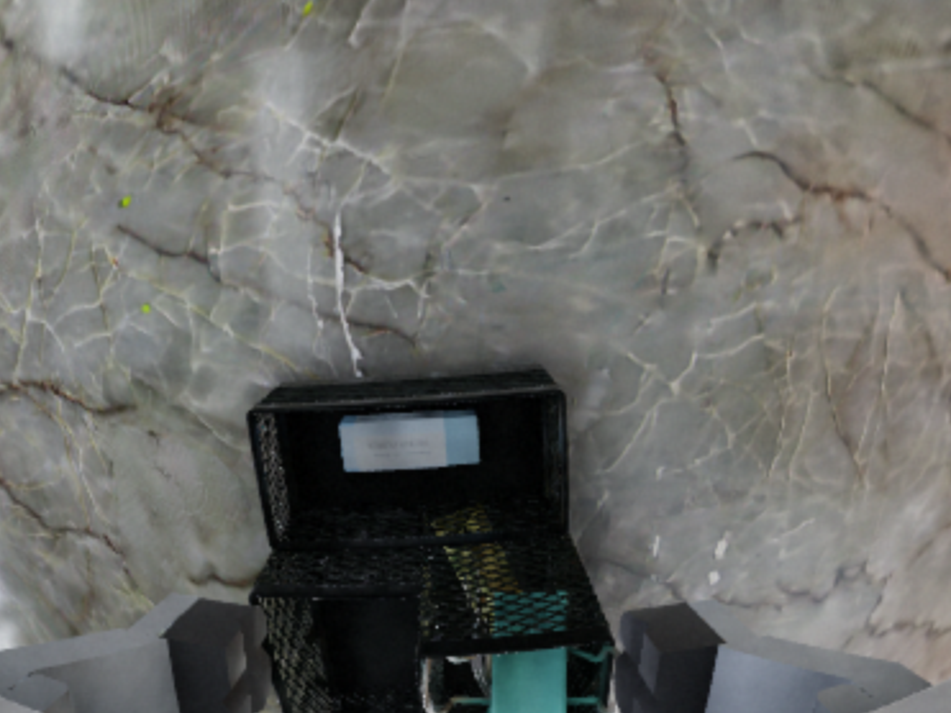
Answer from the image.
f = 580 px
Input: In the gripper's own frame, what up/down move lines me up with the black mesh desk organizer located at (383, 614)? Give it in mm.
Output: Move 68 mm down.
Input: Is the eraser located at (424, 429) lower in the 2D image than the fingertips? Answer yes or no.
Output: No.
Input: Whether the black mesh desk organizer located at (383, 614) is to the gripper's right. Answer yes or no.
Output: no
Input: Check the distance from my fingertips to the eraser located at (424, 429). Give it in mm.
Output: About 127 mm straight-line.
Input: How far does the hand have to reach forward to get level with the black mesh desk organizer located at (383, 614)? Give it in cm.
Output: 15.1 cm or so.
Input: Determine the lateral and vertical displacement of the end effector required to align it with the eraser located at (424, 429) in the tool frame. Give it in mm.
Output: Shift 7 mm left and 18 mm up.
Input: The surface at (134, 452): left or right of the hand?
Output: Easy: left.
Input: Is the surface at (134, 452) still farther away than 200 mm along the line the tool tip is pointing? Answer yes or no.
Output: no
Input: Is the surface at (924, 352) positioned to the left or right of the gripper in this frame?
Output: right
